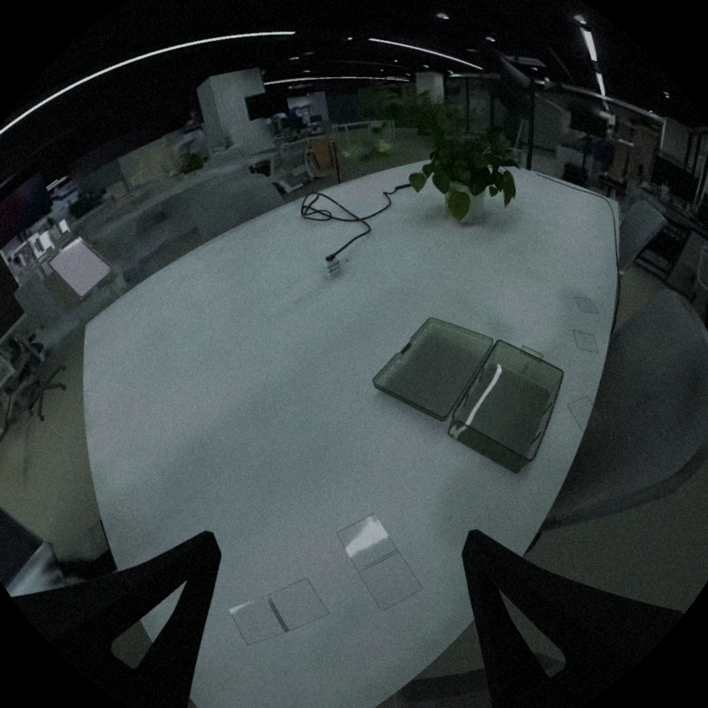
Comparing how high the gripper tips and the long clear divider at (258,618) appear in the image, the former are higher.
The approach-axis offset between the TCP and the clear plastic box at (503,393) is 29.9 centimetres.
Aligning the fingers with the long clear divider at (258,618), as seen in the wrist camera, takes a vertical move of 25.0 centimetres down.
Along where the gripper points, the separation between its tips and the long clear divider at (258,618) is 8.4 centimetres.
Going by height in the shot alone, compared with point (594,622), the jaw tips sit higher.
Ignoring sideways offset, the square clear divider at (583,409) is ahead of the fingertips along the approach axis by 25.0 centimetres.
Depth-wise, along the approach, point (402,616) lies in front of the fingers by 8.7 centimetres.
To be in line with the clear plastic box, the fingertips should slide 22.6 centimetres right.
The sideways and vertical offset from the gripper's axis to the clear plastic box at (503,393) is 22.6 centimetres right and 5.3 centimetres down.
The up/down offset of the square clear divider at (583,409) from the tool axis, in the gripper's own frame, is 7.0 centimetres down.
